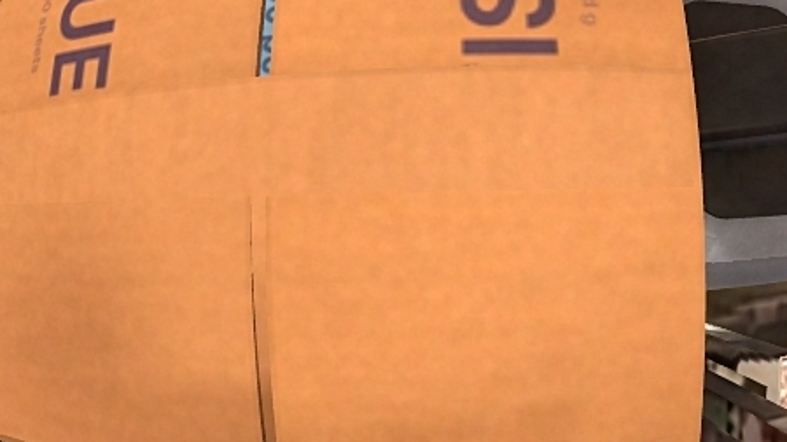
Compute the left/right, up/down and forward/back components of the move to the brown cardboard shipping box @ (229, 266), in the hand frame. left: 7cm, up: 3cm and forward: 4cm
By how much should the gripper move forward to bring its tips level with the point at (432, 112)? about 5cm
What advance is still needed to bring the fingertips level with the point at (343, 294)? about 4cm
